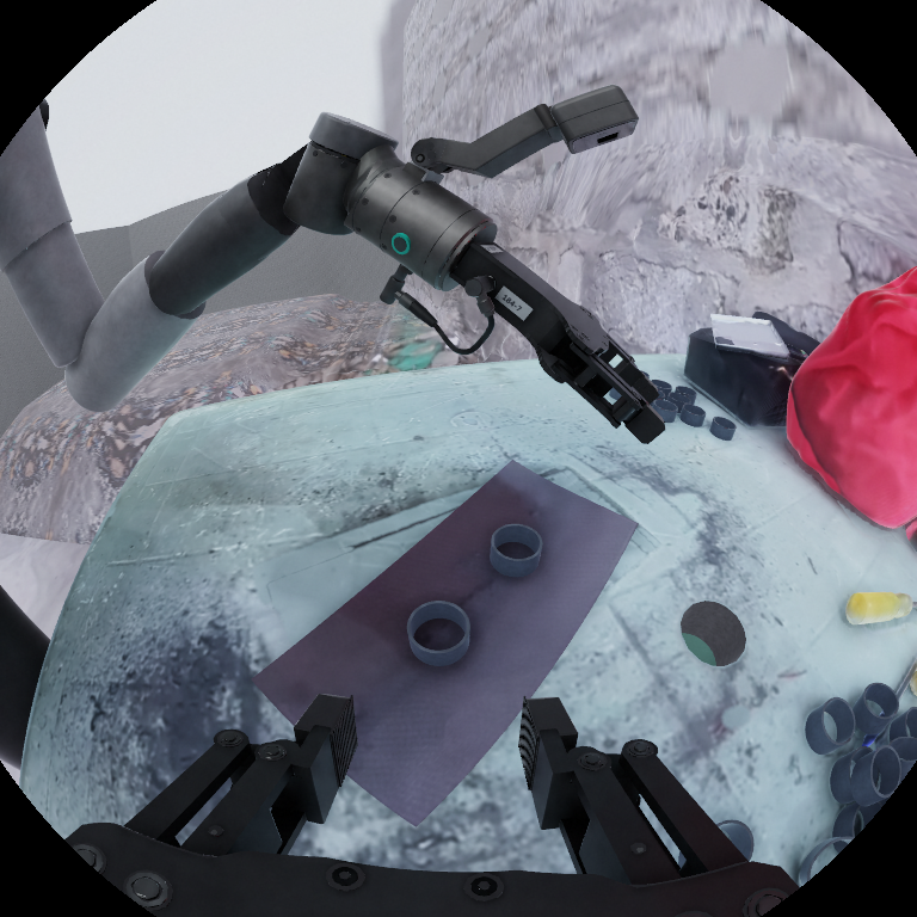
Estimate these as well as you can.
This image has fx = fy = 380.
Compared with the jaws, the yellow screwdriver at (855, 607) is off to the right.
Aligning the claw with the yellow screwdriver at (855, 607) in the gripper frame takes 10 inches to the right and 1 inch down.
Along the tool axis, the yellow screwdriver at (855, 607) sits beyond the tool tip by 2 inches.
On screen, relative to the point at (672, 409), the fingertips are lower.
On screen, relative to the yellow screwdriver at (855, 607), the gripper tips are lower.
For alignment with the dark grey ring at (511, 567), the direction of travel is right.
